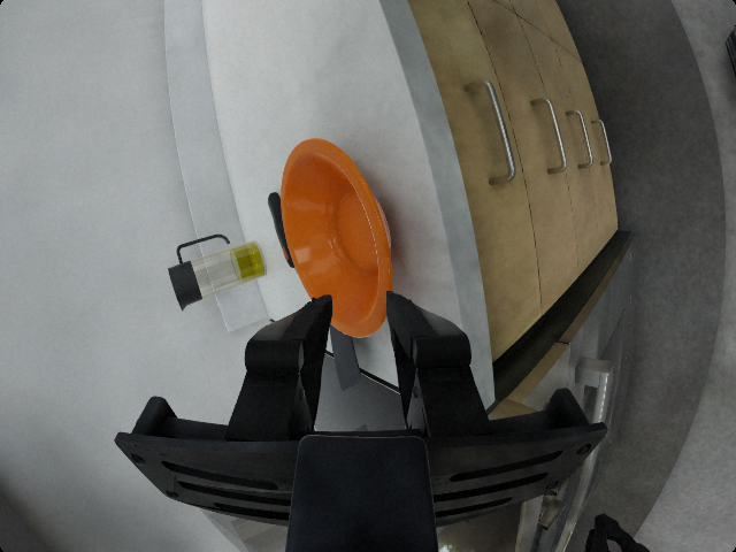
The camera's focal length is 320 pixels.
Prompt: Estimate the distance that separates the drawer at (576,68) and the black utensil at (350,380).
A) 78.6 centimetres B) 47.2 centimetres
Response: A)

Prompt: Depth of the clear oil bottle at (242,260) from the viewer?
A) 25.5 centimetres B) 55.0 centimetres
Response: B)

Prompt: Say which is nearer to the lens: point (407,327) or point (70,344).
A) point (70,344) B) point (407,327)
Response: B)

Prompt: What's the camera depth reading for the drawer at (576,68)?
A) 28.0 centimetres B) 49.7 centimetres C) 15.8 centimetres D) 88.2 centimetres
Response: B)

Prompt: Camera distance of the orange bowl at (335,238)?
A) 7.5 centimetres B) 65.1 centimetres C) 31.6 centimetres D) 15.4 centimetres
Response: C)

